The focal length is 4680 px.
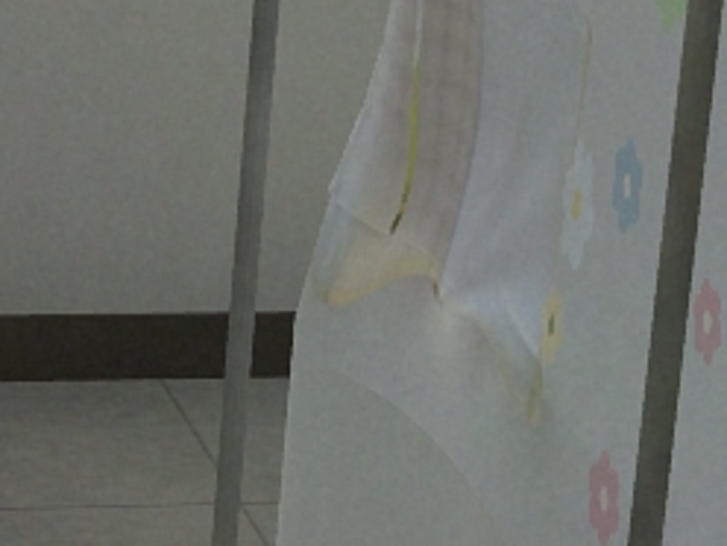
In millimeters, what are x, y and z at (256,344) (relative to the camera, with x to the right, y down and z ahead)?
(-127, 85, 5545)

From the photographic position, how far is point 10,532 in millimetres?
5041

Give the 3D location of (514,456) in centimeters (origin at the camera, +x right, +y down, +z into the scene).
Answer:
(11.2, 13.6, 347.3)

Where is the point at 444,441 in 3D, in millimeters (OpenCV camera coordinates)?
(63, 131, 3640)

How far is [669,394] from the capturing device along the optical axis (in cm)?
295.2

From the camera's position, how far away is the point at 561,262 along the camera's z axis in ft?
11.143

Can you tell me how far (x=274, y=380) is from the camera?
5558 millimetres

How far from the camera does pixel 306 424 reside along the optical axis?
3855 mm

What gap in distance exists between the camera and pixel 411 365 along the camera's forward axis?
3.708m

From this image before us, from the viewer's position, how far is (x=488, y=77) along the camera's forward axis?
358.4cm

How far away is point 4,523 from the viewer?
5063 millimetres

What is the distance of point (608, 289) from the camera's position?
10.800 ft
